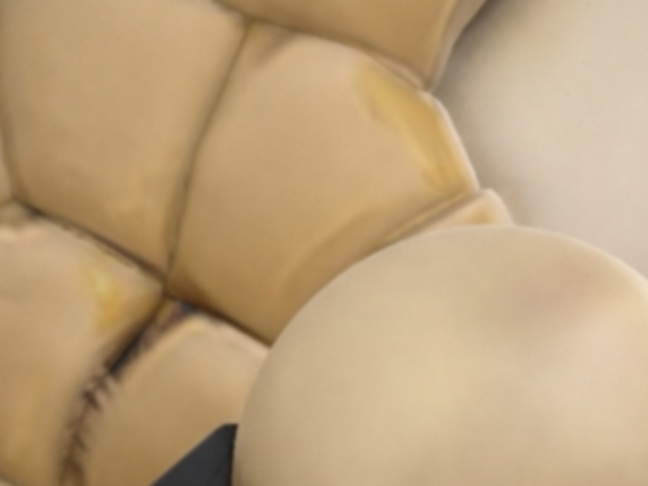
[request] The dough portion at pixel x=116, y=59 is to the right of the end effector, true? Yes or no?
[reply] No.
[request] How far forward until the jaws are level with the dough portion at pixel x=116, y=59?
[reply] Along the tool axis, the dough portion at pixel x=116, y=59 sits beyond the tool tip by 0.079 metres.
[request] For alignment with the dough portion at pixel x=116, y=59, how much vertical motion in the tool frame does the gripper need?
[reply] Seen from the wrist camera, the dough portion at pixel x=116, y=59 sits off the gripper axis vertically, at 0.015 metres up.
